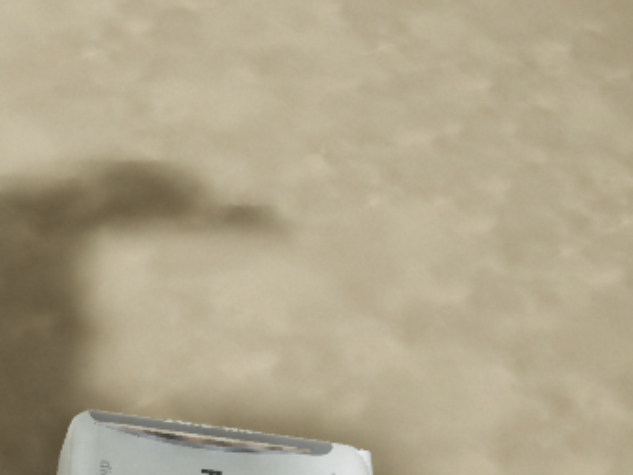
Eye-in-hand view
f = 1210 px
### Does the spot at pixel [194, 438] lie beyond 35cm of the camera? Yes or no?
No

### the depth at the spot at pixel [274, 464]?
24.3cm

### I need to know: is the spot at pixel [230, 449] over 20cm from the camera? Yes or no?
Yes

